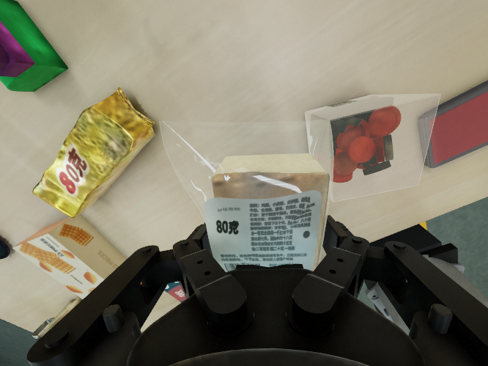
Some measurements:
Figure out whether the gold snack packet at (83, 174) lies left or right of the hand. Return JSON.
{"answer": "left"}
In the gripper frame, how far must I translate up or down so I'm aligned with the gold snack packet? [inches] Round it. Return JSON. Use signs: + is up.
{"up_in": 1}
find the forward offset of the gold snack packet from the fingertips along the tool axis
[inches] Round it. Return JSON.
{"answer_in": 4}
